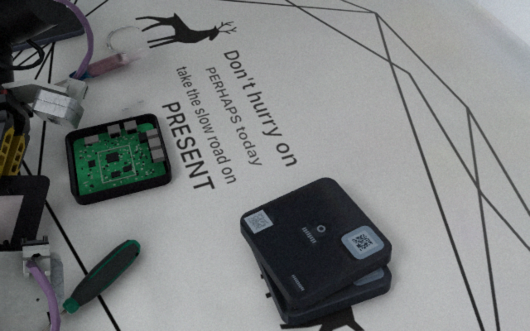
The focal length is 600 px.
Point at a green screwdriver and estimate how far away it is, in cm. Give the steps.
Pixel: (107, 268)
Edge pixels: (90, 270), (107, 287)
Apparent size = sqrt((107 - 90)^2 + (287 - 270)^2) = 24 px
Actual size ≈ 2.3 cm
Distance = focal length * actual size / apparent size = 600 * 2.3 / 24 = 57.5 cm
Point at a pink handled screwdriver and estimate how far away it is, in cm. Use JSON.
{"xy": [103, 63], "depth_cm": 81.0}
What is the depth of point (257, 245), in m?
0.557
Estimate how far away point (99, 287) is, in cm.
56.7
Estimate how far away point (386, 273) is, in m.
0.555
